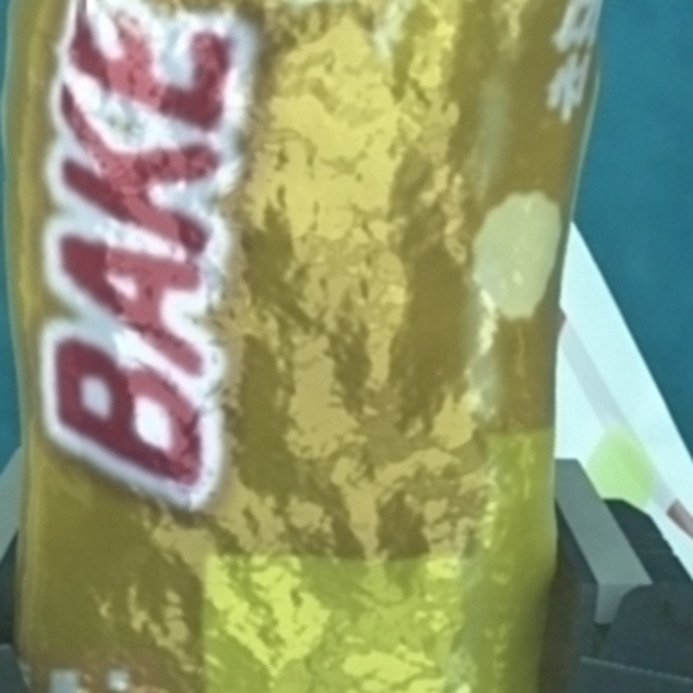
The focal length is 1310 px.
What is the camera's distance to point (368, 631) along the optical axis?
12.2 centimetres

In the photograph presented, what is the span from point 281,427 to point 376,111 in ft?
0.092

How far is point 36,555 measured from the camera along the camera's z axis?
11.8cm

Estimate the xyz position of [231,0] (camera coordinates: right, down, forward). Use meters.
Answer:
(-0.009, -0.027, 0.106)

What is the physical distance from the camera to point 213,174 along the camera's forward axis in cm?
10.9

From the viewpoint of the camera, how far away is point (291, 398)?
0.374ft

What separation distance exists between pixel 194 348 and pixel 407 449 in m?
0.021

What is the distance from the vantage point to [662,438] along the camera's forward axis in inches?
9.83

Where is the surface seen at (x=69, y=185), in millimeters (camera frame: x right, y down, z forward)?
(-23, -13, 108)

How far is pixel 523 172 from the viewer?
112 millimetres

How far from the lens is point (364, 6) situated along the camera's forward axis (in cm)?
10.8

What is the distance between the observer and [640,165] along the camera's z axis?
0.895 feet

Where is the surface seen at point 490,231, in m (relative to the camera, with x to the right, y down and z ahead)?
(0.012, -0.010, 0.112)

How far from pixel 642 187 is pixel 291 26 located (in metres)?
0.179

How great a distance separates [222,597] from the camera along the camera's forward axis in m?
0.119

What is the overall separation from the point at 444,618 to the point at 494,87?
4.8 centimetres
